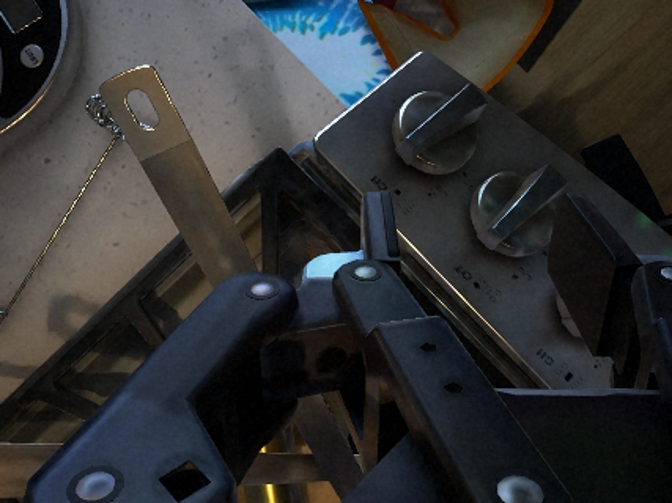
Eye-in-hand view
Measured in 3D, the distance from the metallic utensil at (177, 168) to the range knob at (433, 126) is 193 millimetres.
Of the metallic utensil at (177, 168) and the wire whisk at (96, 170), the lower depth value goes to the metallic utensil.
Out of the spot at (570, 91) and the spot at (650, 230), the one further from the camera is the spot at (570, 91).
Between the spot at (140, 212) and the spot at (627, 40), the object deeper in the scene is the spot at (627, 40).
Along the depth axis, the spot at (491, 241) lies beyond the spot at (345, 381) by 271 millimetres.
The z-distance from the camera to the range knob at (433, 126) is 394 millimetres.
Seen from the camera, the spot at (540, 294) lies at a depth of 414 millimetres.
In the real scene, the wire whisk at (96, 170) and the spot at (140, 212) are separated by 38 millimetres, point to point.
